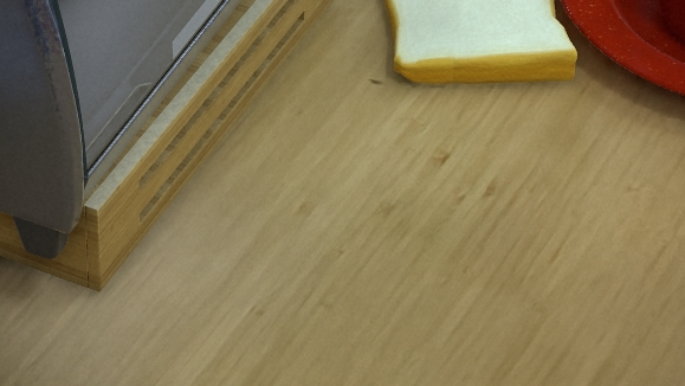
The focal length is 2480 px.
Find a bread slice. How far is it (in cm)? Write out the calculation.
Location: (451, 2)
Edge pixels: (386, 10), (554, 5)
Size in pixels = √((554 - 386)² + (10 - 5)²) = 168 px
Physical size ≈ 10.7 cm
Distance = focal length × physical size / size in pixels = 2480 × 10.7 / 168 = 158.0 cm
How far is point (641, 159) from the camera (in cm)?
149.8
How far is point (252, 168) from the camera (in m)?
1.47
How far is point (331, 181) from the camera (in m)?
1.47
